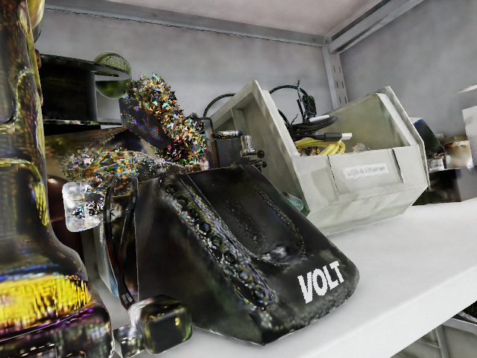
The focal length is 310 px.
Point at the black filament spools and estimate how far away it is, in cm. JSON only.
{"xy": [65, 80], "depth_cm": 30.6}
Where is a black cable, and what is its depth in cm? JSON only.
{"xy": [314, 122], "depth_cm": 38.1}
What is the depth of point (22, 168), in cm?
12.2
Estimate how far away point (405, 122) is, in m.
0.396
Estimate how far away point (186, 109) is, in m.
0.569
